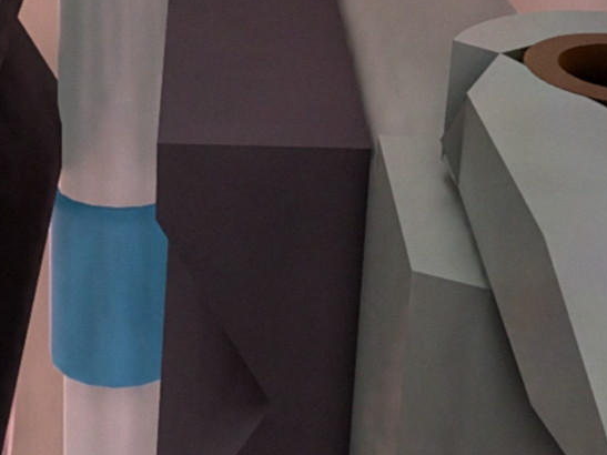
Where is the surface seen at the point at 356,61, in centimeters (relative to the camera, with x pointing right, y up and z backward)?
(0.2, 0.7, -6.2)

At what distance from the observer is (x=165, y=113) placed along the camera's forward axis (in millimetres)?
57

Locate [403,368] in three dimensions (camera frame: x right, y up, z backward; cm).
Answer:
(0.3, -0.4, -4.6)

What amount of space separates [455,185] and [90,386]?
61 millimetres

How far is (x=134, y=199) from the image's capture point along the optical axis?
0.334ft

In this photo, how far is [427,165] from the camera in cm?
5.1

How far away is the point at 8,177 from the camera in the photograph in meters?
0.087

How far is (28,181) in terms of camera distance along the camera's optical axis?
90 mm

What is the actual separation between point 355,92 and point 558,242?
0.080 feet

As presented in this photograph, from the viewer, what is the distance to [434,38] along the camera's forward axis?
0.207 ft

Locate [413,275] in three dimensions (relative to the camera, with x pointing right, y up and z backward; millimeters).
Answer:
(3, -1, -45)

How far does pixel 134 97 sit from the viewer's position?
0.099m

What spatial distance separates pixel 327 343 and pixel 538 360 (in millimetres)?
22

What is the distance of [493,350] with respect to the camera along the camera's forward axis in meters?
0.045

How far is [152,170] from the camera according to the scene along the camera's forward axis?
102 mm
